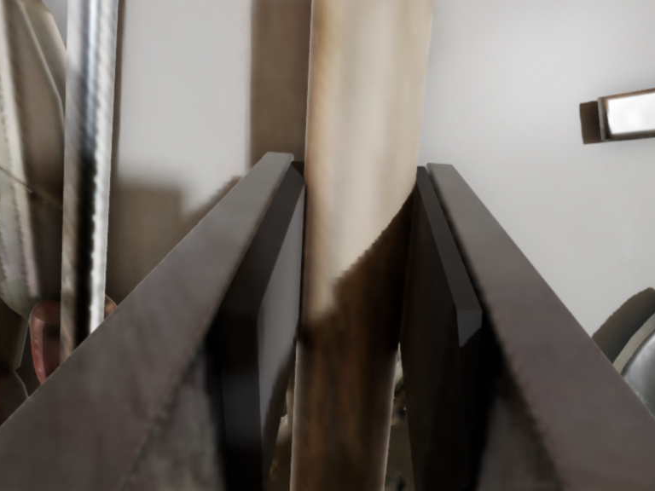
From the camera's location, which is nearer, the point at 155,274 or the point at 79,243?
the point at 155,274

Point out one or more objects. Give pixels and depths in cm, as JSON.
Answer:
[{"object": "wooden drumstick", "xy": [361, 278], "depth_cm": 6.0}]

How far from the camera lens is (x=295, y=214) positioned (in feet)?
0.18

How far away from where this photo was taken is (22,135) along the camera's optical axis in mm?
89

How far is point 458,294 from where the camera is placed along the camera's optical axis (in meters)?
0.04

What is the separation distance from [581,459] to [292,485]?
0.06 m

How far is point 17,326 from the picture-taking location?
0.10m

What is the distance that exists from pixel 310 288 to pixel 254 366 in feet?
0.09

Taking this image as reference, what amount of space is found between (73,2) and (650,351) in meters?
0.12

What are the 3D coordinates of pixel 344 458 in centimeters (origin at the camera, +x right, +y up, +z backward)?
(0.3, -3.0, -6.5)

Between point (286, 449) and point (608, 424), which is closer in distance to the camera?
point (608, 424)

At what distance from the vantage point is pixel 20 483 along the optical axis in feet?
0.07

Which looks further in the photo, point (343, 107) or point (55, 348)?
point (55, 348)

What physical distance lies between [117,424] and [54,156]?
81mm

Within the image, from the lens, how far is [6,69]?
86 millimetres

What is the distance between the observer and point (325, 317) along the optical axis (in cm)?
6.2

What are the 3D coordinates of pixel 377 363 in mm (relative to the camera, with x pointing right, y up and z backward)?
(7, -16, -63)

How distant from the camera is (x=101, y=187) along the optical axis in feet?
0.26
